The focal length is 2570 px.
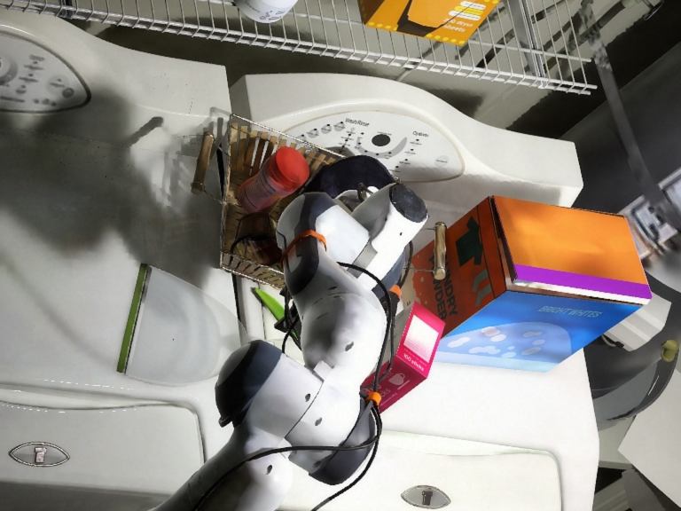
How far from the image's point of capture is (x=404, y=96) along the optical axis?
166.35 inches

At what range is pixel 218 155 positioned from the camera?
418.8 centimetres

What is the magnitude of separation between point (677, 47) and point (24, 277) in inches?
53.26

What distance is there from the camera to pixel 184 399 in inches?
154.94

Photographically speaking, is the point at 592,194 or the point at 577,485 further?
the point at 592,194

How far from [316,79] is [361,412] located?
1.041m

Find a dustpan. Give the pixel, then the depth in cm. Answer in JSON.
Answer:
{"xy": [165, 340], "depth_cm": 394.8}

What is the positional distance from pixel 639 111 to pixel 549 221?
550mm

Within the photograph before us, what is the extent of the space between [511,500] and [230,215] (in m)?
0.672

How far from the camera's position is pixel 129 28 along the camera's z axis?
446.8 centimetres

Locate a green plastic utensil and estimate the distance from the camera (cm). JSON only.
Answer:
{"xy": [265, 298], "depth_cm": 406.4}

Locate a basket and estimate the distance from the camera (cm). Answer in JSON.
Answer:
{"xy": [200, 166], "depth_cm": 394.9}

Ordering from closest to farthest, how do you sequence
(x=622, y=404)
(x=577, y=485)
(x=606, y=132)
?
(x=577, y=485) < (x=606, y=132) < (x=622, y=404)

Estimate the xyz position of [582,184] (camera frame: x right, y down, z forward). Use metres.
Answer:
(0.421, -0.124, 4.470)

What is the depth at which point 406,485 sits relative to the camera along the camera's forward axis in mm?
4136

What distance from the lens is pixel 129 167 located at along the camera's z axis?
4059 millimetres

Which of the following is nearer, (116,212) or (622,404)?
(116,212)

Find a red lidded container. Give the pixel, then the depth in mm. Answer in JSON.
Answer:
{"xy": [282, 168], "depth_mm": 4026}

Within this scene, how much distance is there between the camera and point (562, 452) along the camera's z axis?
14.067ft

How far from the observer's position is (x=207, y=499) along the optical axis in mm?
3213

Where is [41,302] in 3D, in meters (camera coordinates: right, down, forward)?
(-0.450, 0.071, 3.861)
